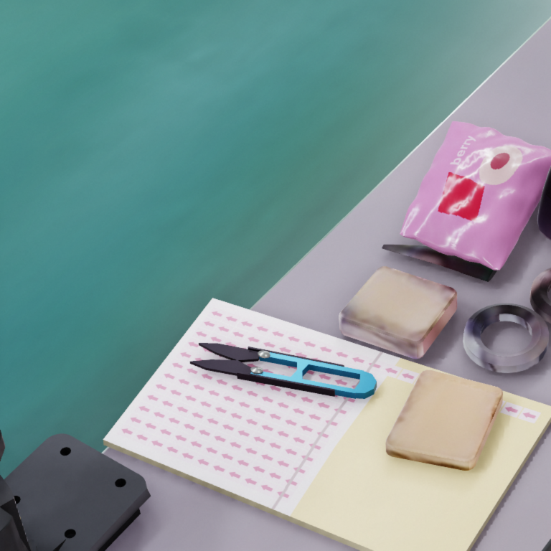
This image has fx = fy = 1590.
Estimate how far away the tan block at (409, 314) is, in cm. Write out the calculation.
True size: about 5.6 cm
Opposite edges: (353, 296), (444, 326)
Size in the image = sqrt((444 - 353)^2 + (326 - 296)^2) = 96 px
Distance from the camera = focal length * true size / size in the image = 1590 * 5.6 / 96 = 92.8 cm
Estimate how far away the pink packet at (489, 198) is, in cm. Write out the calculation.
True size: about 7.0 cm
Opposite edges: (428, 171), (530, 216)
Size in the image = sqrt((530 - 428)^2 + (216 - 171)^2) = 111 px
Distance from the camera = focal length * true size / size in the image = 1590 * 7.0 / 111 = 100.3 cm
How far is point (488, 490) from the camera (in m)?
0.843
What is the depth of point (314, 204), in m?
1.061
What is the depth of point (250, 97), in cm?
115.1
